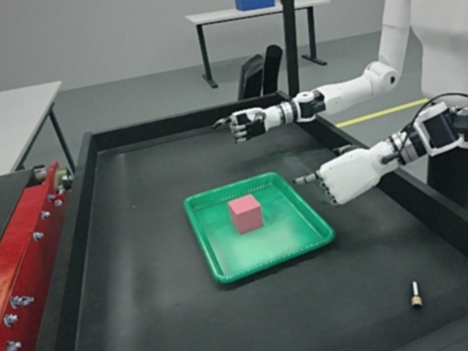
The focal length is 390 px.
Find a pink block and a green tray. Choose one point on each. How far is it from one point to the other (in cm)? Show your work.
Pink block: pixel (251, 217), depth ≈ 87.2 cm
Green tray: pixel (235, 262), depth ≈ 80.1 cm
Gap across the image ≈ 8.6 cm
Depth gap = 87.2 − 80.1 = 7.1 cm
Total distance = √(gap across the image² + depth gap²) = √(8.6² + 7.1²) = 11.2 cm
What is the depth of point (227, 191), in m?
1.027
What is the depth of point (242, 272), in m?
0.733
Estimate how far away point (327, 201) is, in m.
0.966
